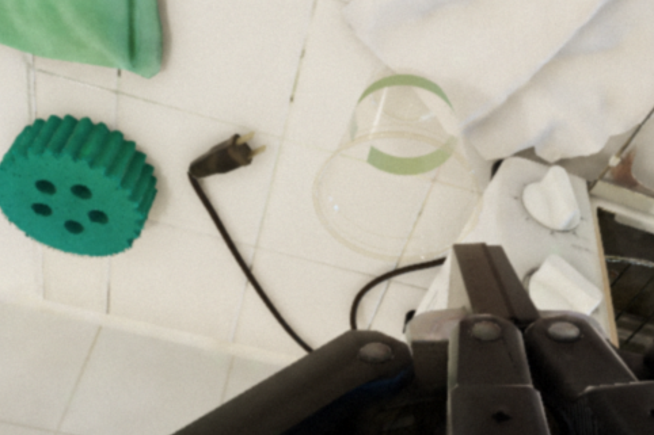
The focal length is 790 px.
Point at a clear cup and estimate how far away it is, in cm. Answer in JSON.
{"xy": [402, 166], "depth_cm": 50.7}
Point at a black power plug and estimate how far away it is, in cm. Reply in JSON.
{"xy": [221, 159], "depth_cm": 54.0}
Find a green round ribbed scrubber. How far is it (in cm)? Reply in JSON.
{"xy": [101, 208], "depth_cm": 54.5}
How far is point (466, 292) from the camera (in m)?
0.147
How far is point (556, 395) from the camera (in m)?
0.115
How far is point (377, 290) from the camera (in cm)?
65.2
